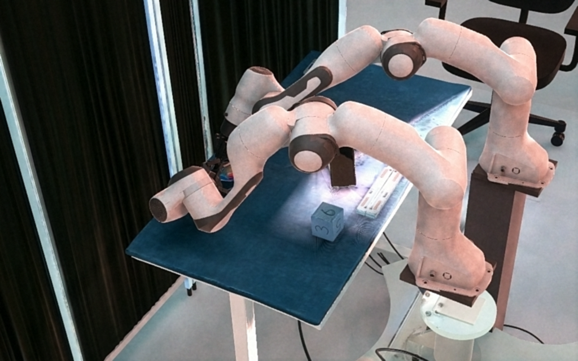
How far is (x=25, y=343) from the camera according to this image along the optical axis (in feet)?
8.41

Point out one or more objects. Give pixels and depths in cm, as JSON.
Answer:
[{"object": "light blue numbered cube", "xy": [326, 221], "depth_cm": 247.2}, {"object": "folded laptop stand", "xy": [370, 209], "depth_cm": 258.7}]

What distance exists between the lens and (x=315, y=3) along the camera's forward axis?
338.5cm

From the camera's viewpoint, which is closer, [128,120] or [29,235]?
[29,235]

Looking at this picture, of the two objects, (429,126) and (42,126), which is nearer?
(42,126)

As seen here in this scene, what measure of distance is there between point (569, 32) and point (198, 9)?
1.45 m

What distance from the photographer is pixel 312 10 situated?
11.152 ft

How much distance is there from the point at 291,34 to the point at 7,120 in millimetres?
1451

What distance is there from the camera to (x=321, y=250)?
248.6 centimetres

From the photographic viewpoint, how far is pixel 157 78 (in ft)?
9.19

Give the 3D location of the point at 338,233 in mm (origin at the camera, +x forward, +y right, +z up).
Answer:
(2531, 140, -148)

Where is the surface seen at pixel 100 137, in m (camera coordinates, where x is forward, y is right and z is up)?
(2.648, -0.552, 0.127)

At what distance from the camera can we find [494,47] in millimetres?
2473

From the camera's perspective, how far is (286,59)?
11.545ft

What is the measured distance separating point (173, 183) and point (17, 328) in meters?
0.61

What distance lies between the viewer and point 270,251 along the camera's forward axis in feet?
8.16

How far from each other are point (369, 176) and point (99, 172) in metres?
0.81

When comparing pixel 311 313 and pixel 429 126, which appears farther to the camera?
pixel 429 126
